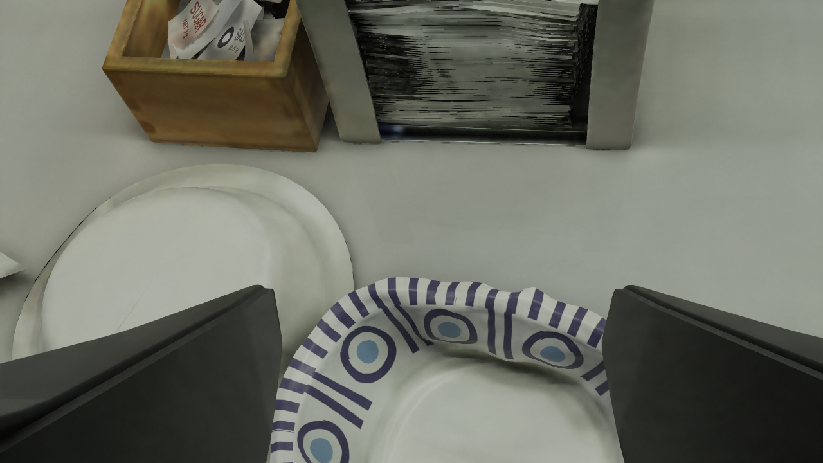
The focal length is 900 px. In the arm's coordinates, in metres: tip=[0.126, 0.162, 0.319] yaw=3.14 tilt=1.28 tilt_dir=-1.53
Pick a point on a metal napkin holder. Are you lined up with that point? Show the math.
Metal napkin holder: pixel (344, 58)
Where the gripper would land if lowered straight down: below the image
Error right in the image ≈ -0.057 m
Error up in the image ≈ 0.200 m
Image right, in the arm's axes = (cos(yaw), sin(yaw)) = (cos(3.14), sin(3.14)) = (-1.000, 0.002)
Image up, in the arm's axes = (-sin(yaw), cos(yaw)) = (-0.002, -1.000)
Move = error right × image right + error up × image up = -0.057 × (-1.000, 0.002) + 0.200 × (-0.002, -1.000) = (0.057, -0.200) m
Goal = tip + move = (0.126, 0.162) + (0.057, -0.200) = (0.183, -0.038) m
Distance to move = √(0.057² + (-0.200)²) = 0.208 m
Lined up (within 0.02 m)? 0.208 ≥ 0.02, so no
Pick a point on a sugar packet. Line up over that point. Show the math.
Sugar packet: pixel (187, 29)
Where the gripper would land if lowered straight down: below the image
Error right in the image ≈ -0.136 m
Error up in the image ≈ 0.235 m
Image right, in the arm's axes = (cos(yaw), sin(yaw)) = (cos(3.14), sin(3.14)) = (-1.000, 0.002)
Image up, in the arm's axes = (-sin(yaw), cos(yaw)) = (-0.002, -1.000)
Move = error right × image right + error up × image up = -0.136 × (-1.000, 0.002) + 0.235 × (-0.002, -1.000) = (0.136, -0.235) m
Goal = tip + move = (0.126, 0.162) + (0.136, -0.235) = (0.262, -0.073) m
Distance to move = √(0.136² + (-0.235)²) = 0.272 m
Lined up already (within 0.02 m)? 0.272 ≥ 0.02, so no
